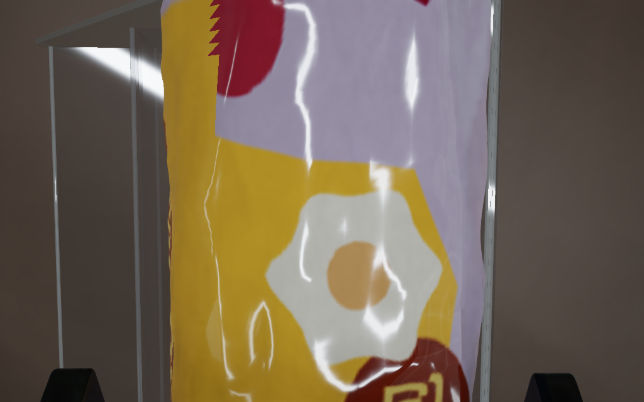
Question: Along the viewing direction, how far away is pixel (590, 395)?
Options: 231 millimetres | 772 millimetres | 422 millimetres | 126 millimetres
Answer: 422 millimetres

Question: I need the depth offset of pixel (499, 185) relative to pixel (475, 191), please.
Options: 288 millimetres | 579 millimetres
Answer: 288 millimetres

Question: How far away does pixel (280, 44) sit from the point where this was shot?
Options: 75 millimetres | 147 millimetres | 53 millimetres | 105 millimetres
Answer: 105 millimetres

